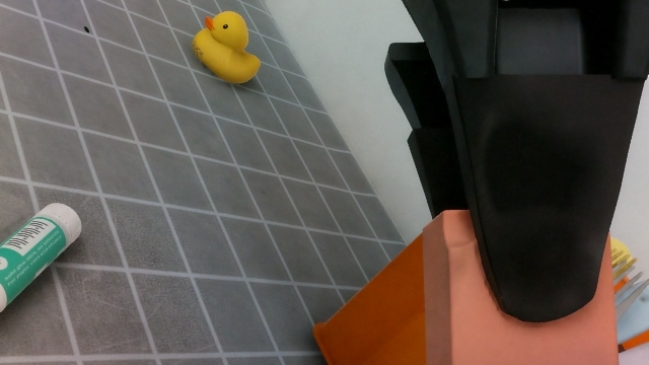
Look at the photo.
Report the depth value at the spot at pixel <574, 162>.
About 6.0 in.
Along the viewing direction, how far away is the spot at pixel <91, 257>?
About 13.7 in.
From where this photo was taken, how far away is the spot at pixel <21, 189>?
About 13.7 in.
Give me the range from the camera to the grey fork near <622, 308>.
About 13.8 in.
Tell me how far it is between the grey fork near <622, 308> and the yellow rubber duck near <233, 64>.
About 12.9 in.
The spot at pixel <164, 101> is less than 9 in from camera, true?
No.
Checking: how far is the yellow rubber duck near <233, 64> from my camera right now?
About 22.0 in.
Which is farther away in this picture, the spot at pixel <93, 181> or the spot at pixel <547, 361>?
The spot at pixel <93, 181>.
